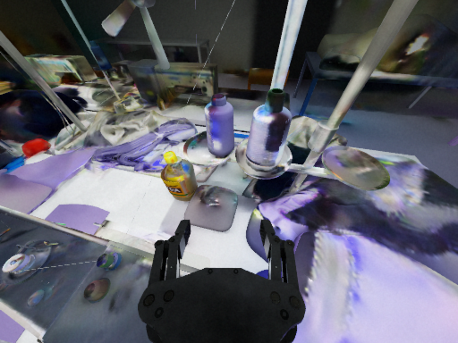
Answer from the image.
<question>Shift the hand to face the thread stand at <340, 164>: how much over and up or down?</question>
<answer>Right: 24.6 cm, up: 0.0 cm</answer>
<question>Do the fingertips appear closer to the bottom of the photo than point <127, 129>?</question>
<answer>Yes</answer>
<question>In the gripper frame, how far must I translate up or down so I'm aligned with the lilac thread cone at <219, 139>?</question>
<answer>Up: 5.5 cm</answer>
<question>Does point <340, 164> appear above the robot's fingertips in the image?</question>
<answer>Yes</answer>
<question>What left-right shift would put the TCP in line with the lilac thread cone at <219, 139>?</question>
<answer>Left: 1.5 cm</answer>
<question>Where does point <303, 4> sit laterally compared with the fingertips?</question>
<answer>Right: 14.8 cm</answer>
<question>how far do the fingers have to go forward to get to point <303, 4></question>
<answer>About 26.5 cm</answer>
